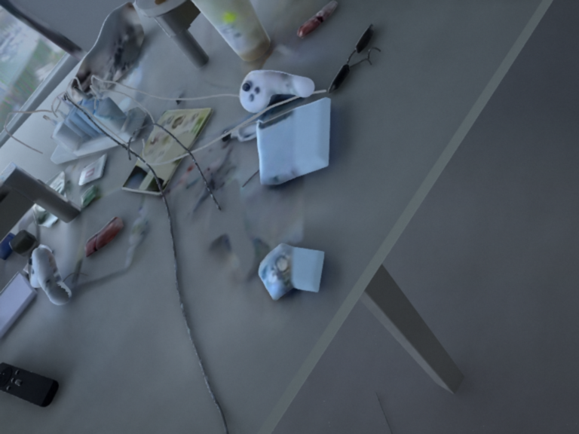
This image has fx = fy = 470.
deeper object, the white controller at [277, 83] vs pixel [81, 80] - pixel [81, 80]
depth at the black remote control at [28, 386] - 26.2 inches
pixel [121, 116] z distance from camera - 36.1 inches
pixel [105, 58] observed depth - 46.5 inches
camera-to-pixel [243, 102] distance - 30.3 inches
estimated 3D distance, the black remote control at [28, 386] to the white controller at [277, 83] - 22.8 inches
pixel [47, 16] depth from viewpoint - 66.8 inches
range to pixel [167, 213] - 29.2 inches
